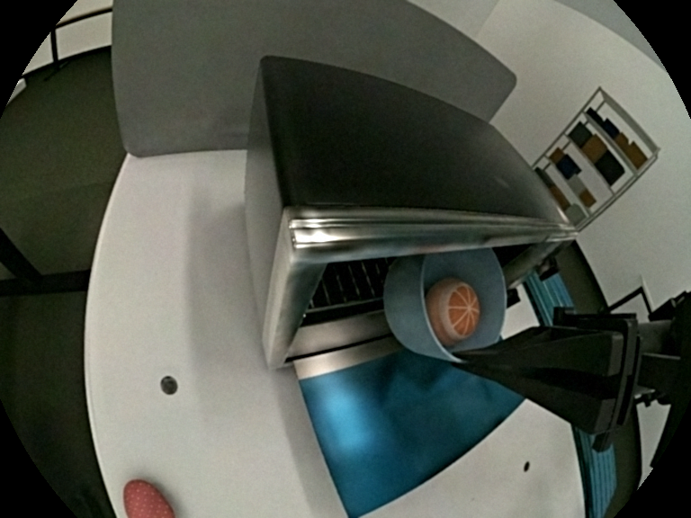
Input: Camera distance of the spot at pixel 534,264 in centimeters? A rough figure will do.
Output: 26 cm
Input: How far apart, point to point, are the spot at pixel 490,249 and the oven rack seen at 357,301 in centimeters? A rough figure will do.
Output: 13 cm
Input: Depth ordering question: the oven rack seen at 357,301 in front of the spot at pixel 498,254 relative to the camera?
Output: Yes
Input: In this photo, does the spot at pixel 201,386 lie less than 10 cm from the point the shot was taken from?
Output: No
